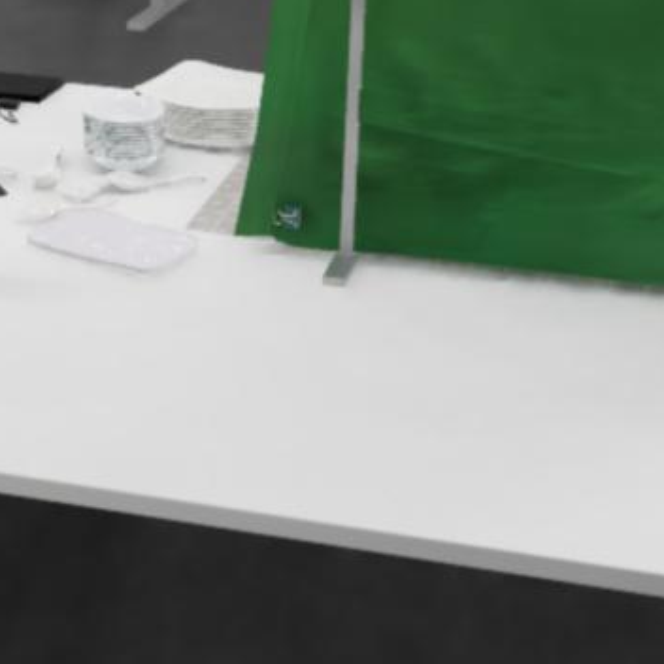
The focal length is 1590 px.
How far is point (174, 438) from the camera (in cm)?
169.8
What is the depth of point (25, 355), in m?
1.878
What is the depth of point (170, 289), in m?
2.077
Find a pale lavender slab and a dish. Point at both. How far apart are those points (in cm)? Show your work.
Pale lavender slab: pixel (89, 234), depth ≈ 221.5 cm
Dish: pixel (104, 110), depth ≈ 255.5 cm
Gap across the image ≈ 19.4 cm
Depth gap = 255.5 − 221.5 = 34.0 cm
Distance = √(gap across the image² + depth gap²) = √(19.4² + 34.0²) = 39.1 cm
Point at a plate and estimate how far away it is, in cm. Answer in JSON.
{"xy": [242, 89], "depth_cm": 274.9}
